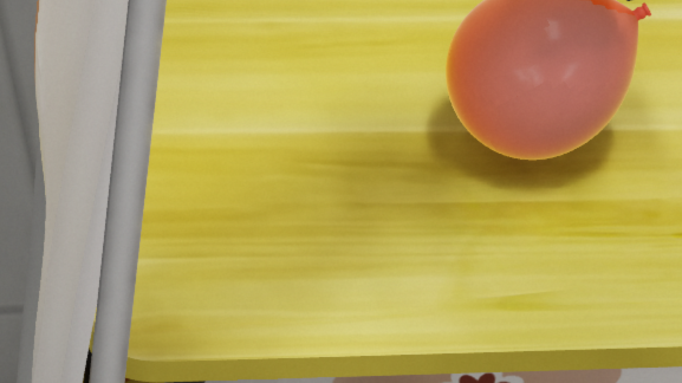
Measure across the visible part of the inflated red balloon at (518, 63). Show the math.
Real size ≈ 13.7 cm
Edges: (450, 44), (626, 93)
Size in pixels = √((626 − 450)² + (93 − 44)²) = 183 px
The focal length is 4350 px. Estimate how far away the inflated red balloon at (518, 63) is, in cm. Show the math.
Distance from the camera = focal length × real size / size in pixels = 4350 × 13.7 / 183 = 325.7 cm
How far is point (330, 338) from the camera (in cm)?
311.0
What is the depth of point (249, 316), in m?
3.12
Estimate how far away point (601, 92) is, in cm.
323.4
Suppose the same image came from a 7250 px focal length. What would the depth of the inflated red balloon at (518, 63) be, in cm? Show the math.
Distance from the camera = focal length × real size / size in pixels = 7250 × 13.7 / 183 = 542.8 cm
